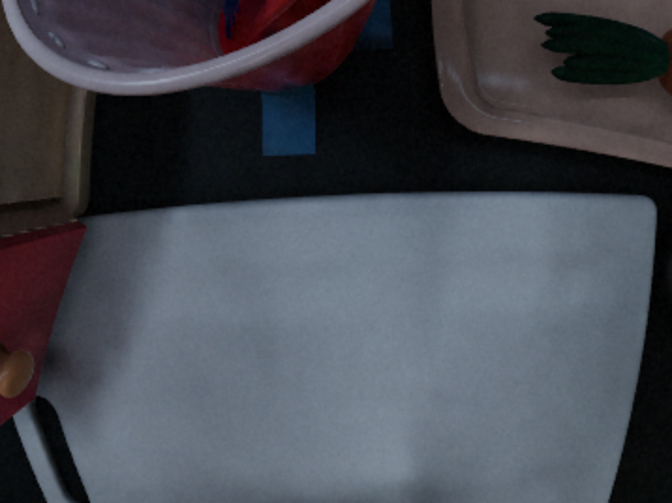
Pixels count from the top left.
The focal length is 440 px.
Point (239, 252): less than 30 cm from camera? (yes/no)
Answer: Yes
